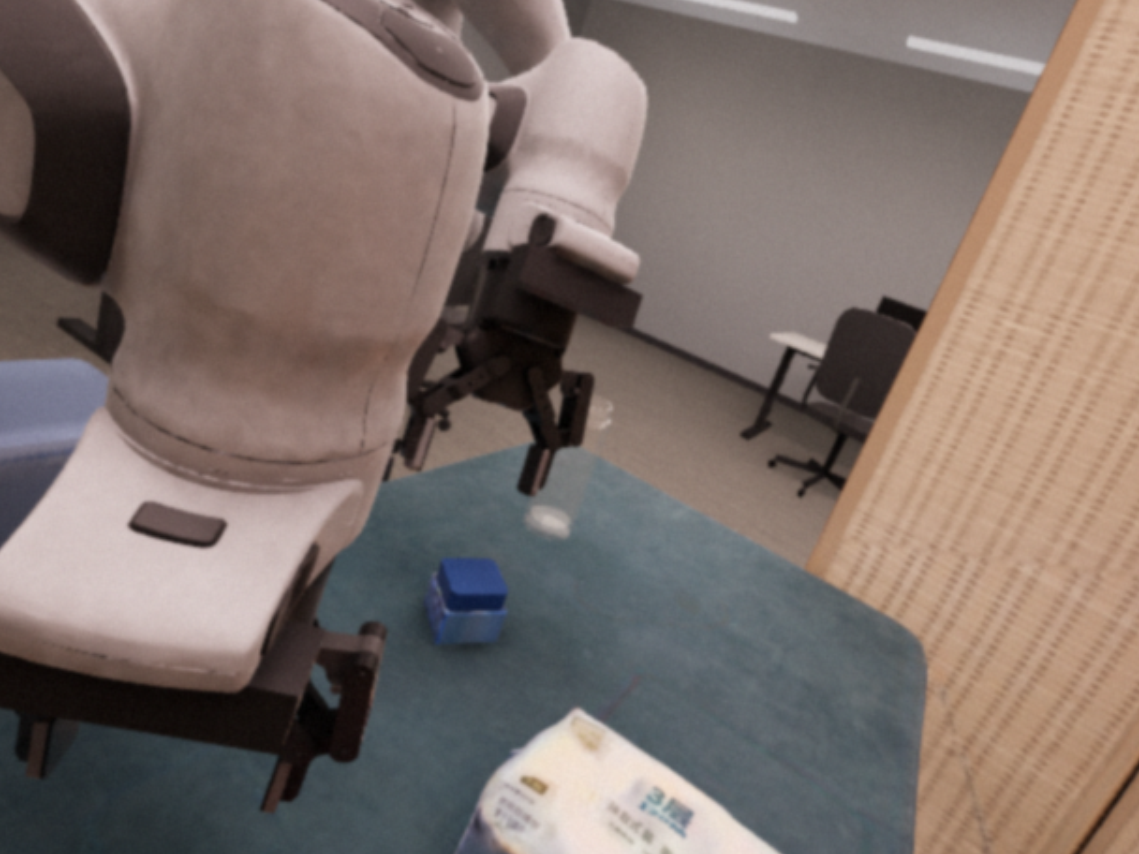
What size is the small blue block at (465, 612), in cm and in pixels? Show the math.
Real size ≈ 7.9 cm
Edge pixels: (465, 558), (465, 642)
Size in pixels = 642 − 558 = 84 px
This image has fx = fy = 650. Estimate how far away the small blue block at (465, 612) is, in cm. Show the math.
Depth = focal length × real size / size in pixels = 650 × 7.9 / 84 = 61.1 cm
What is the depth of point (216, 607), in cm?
16.6
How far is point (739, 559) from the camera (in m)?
0.994
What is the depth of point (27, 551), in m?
0.157
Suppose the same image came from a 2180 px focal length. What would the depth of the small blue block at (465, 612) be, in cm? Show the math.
Depth = focal length × real size / size in pixels = 2180 × 7.9 / 84 = 205.0 cm
